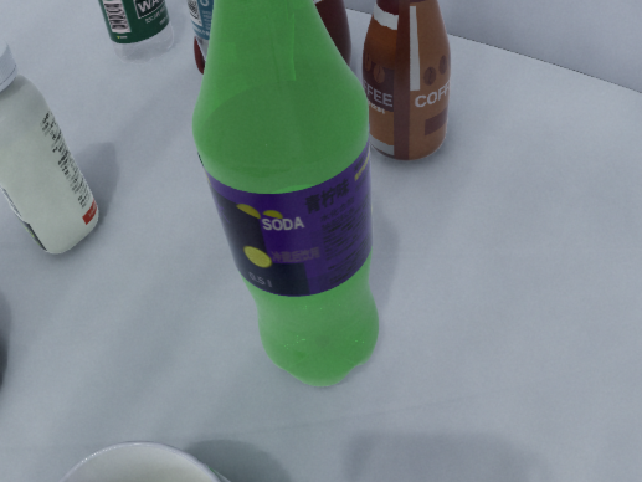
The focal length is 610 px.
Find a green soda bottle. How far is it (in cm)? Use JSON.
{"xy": [263, 59], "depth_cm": 17.0}
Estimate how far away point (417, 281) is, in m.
0.362
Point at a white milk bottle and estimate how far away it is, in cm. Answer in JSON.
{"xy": [47, 170], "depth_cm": 33.0}
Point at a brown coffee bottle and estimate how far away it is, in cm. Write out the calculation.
Position in the image: (417, 126)
Opposite edges: (365, 38), (447, 38)
Size in pixels = 447 − 365 = 82 px
True size ≈ 5.2 cm
Distance = focal length × true size ÷ size in pixels = 610 × 5.2 ÷ 82 = 38.7 cm
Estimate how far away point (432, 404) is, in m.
0.310
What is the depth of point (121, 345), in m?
0.330
